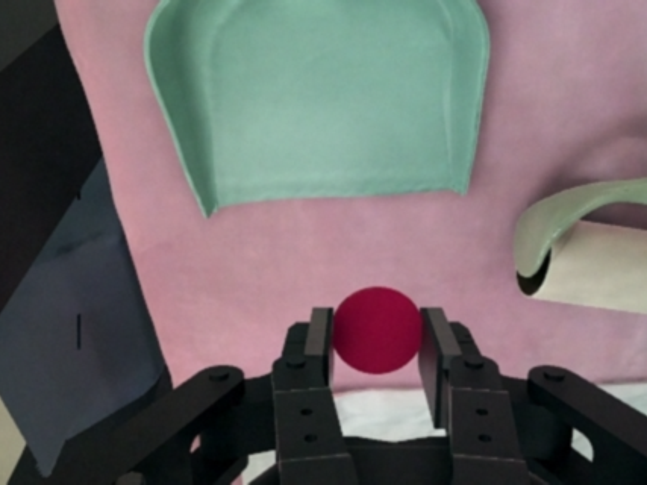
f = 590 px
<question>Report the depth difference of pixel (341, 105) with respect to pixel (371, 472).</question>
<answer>~17cm.</answer>
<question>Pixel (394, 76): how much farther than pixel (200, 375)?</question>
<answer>~13cm.</answer>
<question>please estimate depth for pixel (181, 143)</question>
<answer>~28cm.</answer>
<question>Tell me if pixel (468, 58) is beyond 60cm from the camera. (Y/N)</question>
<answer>N.</answer>
